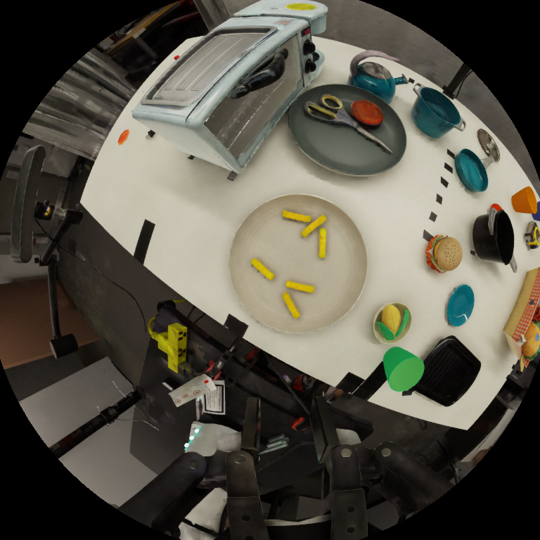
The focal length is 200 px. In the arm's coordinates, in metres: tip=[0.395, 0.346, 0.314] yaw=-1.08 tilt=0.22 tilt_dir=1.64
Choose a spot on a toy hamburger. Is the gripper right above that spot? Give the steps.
Toy hamburger: at (444, 249)
Where the gripper would land: (303, 304)
Offset right in the picture ~ 0.267 m
Offset up in the picture ~ 0.110 m
Picture right, in the arm's axes = (cos(yaw), sin(yaw)) = (cos(-1.08), sin(-1.08)) = (0.471, -0.882)
Picture up, in the arm's axes = (-sin(yaw), cos(yaw)) = (0.882, 0.471)
Move = offset right * picture right + offset up * picture up = 0.267 * (0.471, -0.882) + 0.110 * (0.882, 0.471) = (0.223, -0.184) m
Goal = tip + move = (0.395, 0.346) + (0.223, -0.184) = (0.618, 0.162) m
Length of the move = sqrt(0.223**2 + (-0.184)**2) = 0.289 m
Lined up (within 0.02 m)? 0.289 >= 0.02, so no
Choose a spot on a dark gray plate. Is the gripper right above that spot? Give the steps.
Dark gray plate: at (325, 138)
Where the gripper would land: (303, 304)
Offset right in the picture ~ 0.052 m
Offset up in the picture ~ 0.336 m
Picture right, in the arm's axes = (cos(yaw), sin(yaw)) = (cos(-1.08), sin(-1.08)) = (0.471, -0.882)
Picture up, in the arm's axes = (-sin(yaw), cos(yaw)) = (0.882, 0.471)
Move = offset right * picture right + offset up * picture up = 0.052 * (0.471, -0.882) + 0.336 * (0.882, 0.471) = (0.321, 0.112) m
Goal = tip + move = (0.395, 0.346) + (0.321, 0.112) = (0.716, 0.458) m
Length of the move = sqrt(0.321**2 + 0.112**2) = 0.340 m
Lined up (within 0.02 m)? 0.340 >= 0.02, so no
